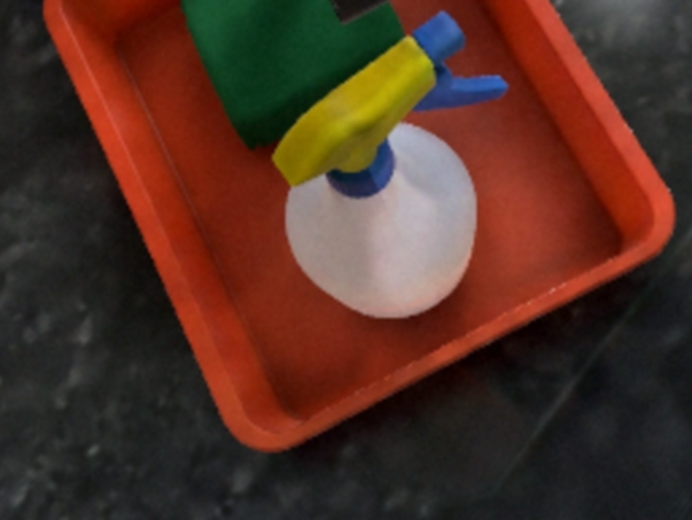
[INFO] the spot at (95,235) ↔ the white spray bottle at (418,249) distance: 21.0 centimetres
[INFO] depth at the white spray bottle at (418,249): 53.1 centimetres
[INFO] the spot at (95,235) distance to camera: 64.1 centimetres
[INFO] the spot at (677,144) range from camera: 60.1 centimetres
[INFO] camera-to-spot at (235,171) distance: 63.3 centimetres
